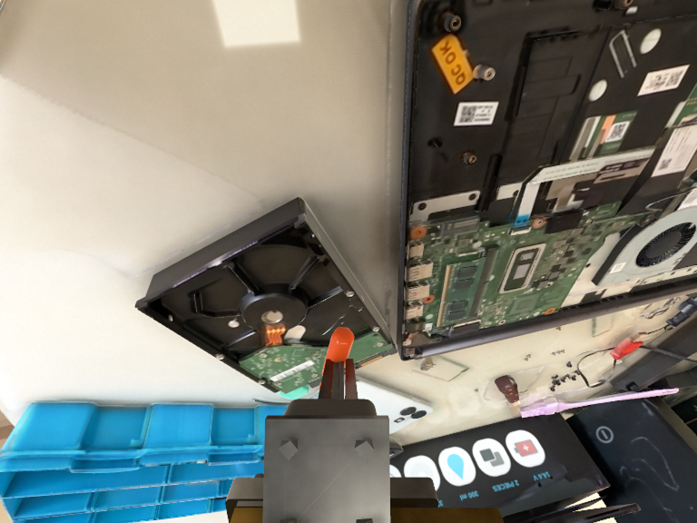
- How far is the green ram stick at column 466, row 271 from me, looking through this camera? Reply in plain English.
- About 20.9 centimetres.
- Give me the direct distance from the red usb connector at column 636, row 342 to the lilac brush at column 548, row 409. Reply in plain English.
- 17.6 centimetres
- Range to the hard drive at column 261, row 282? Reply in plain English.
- Looks like 17.6 centimetres.
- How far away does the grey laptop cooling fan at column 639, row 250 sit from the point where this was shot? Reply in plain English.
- 23.5 centimetres.
